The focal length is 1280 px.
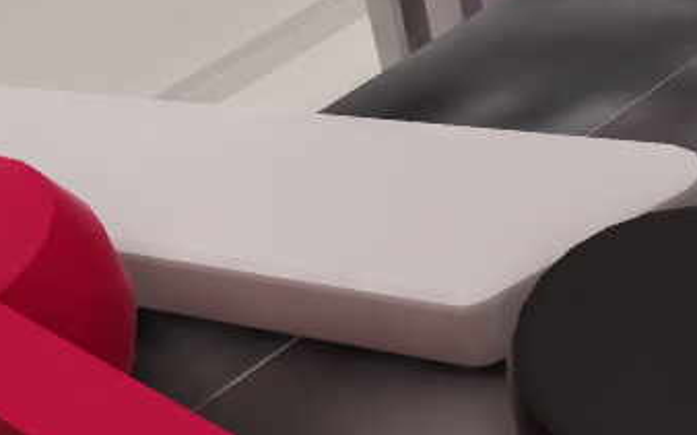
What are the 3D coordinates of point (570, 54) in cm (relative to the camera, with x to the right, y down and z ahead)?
(3.9, -2.8, 22.3)

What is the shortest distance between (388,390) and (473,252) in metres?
0.02

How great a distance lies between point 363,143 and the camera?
19.4 cm

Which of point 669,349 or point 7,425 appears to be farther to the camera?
point 669,349

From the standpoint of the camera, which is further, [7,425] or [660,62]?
[660,62]

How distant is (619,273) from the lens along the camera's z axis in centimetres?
15.0

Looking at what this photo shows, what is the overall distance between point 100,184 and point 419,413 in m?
0.07

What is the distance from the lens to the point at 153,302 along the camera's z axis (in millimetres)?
193

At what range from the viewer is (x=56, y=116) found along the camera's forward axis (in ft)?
0.72

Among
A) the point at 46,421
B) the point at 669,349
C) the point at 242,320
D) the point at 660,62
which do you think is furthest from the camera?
the point at 660,62

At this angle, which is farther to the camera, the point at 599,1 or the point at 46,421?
the point at 599,1

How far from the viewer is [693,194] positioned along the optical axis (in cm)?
17.2

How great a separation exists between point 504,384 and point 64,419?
98mm

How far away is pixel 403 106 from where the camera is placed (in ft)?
0.73

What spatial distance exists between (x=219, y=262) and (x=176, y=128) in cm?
3.5

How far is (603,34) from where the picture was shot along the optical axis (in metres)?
0.23

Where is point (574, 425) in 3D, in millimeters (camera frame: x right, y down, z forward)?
(24, 22, 134)

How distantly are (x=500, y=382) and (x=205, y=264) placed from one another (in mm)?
45

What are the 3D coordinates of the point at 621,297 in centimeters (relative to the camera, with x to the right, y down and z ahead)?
(3.2, 0.9, 14.6)

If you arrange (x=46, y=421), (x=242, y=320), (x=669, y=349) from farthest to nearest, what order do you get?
(x=242, y=320) > (x=669, y=349) > (x=46, y=421)

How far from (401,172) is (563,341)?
0.05 meters

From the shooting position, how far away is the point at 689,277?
146mm

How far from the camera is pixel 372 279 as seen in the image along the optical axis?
17.1 centimetres
